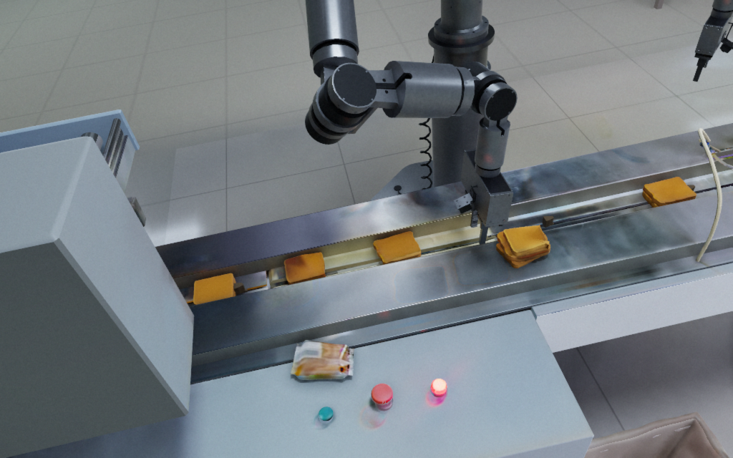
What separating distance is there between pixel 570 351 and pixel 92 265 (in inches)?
65.03

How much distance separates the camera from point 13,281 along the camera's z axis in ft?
1.616

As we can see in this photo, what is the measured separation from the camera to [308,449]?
874 millimetres

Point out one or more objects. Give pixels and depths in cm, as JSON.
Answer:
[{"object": "toast slices", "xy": [522, 242], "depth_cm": 104.3}, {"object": "cream hose", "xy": [703, 140], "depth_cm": 98.1}, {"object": "wrapped bread packet", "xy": [313, 362], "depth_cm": 96.1}]

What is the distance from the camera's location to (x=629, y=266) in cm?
105.7

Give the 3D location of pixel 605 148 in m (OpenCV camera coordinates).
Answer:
(1.166, -0.393, 2.554)

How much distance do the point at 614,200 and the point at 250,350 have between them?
0.874m

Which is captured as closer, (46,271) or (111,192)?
(46,271)

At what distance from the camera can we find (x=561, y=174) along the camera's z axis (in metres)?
1.234

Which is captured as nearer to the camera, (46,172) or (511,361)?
(46,172)

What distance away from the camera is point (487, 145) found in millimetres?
904

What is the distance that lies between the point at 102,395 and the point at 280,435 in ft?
1.136

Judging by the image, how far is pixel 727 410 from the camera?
5.256ft

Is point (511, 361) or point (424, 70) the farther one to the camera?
point (511, 361)

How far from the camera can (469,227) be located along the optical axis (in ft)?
3.928

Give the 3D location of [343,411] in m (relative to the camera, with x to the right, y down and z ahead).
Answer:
(-0.041, 0.320, 0.915)

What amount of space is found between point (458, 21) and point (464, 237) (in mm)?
525

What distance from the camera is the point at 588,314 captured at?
1.039 meters
